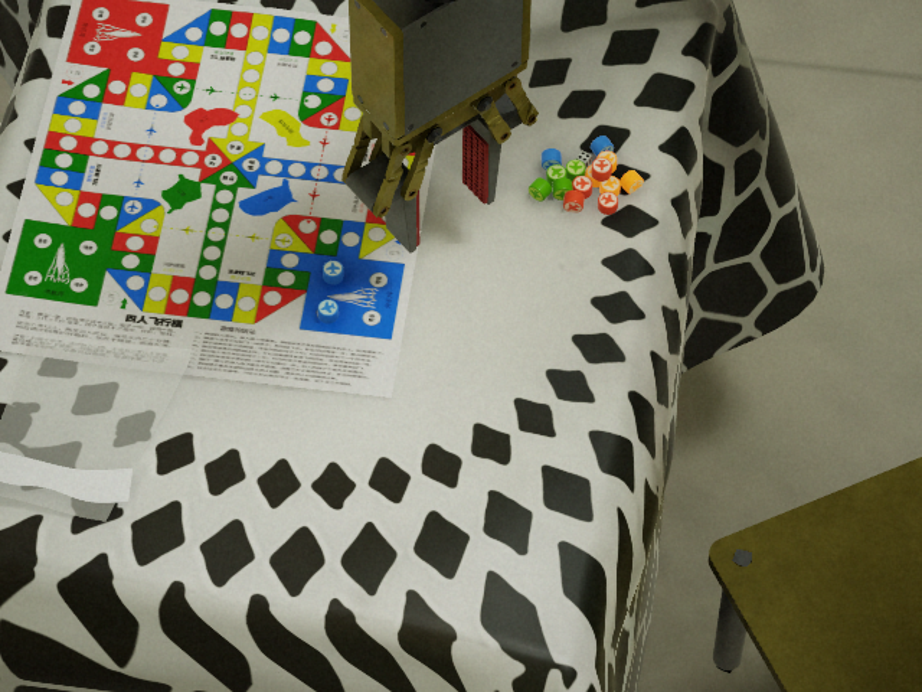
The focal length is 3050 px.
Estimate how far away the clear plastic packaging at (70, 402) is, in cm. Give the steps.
True span ≈ 8.8 cm
Opposite edges: (10, 397), (163, 411)
Apparent span = sqrt((163 - 10)^2 + (411 - 397)^2) = 154 px
Distance from the camera = focal length * true span / apparent span = 3050 * 8.8 / 154 = 174.3 cm
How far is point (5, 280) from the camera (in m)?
1.781
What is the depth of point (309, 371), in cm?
174.9
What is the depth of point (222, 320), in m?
1.769
